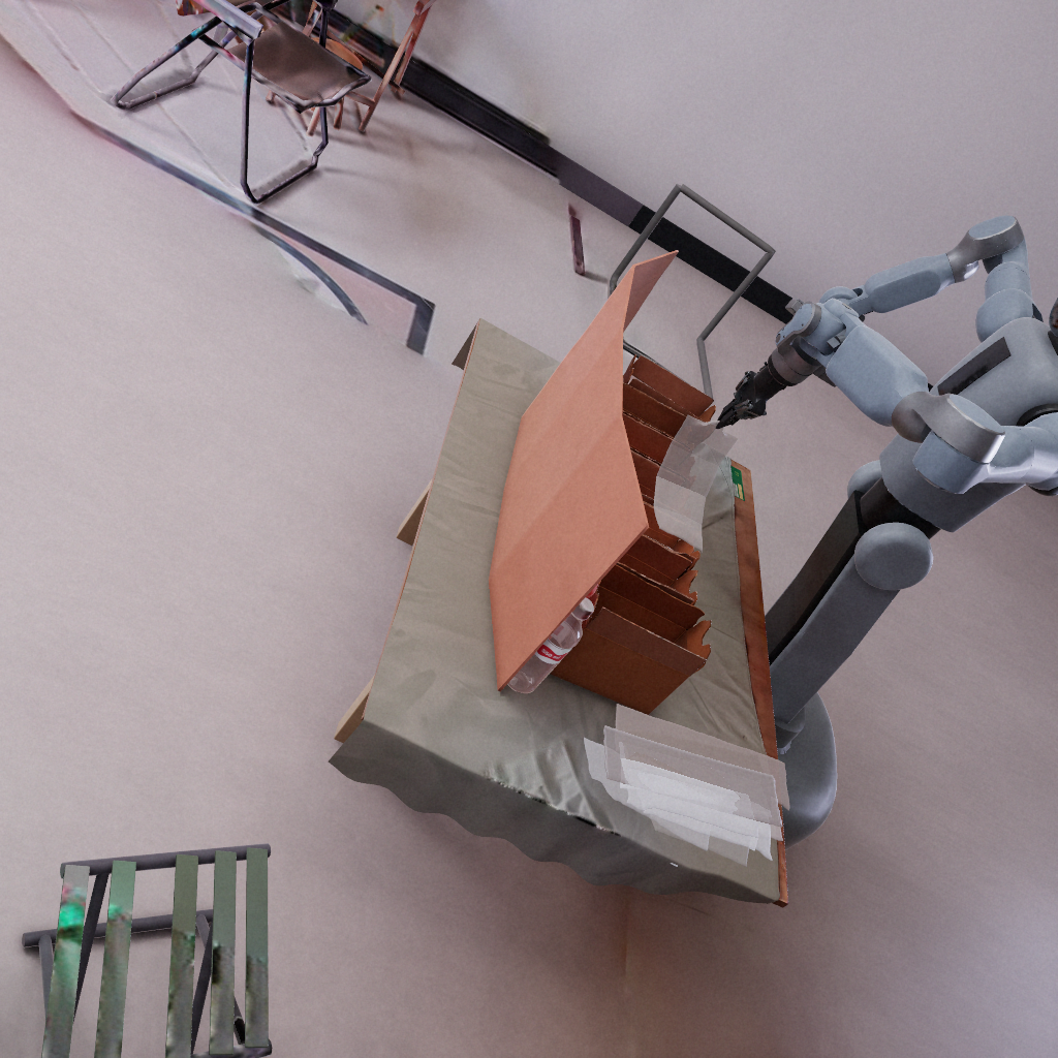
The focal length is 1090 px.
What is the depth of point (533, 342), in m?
3.650
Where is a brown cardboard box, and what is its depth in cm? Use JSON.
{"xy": [649, 564], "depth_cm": 201.2}
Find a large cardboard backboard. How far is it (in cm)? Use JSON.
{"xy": [588, 454], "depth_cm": 176.7}
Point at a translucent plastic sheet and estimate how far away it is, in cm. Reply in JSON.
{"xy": [756, 789], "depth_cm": 194.3}
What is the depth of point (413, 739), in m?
1.659
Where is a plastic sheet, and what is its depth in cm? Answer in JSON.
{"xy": [702, 463], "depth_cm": 208.5}
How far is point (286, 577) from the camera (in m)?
2.413
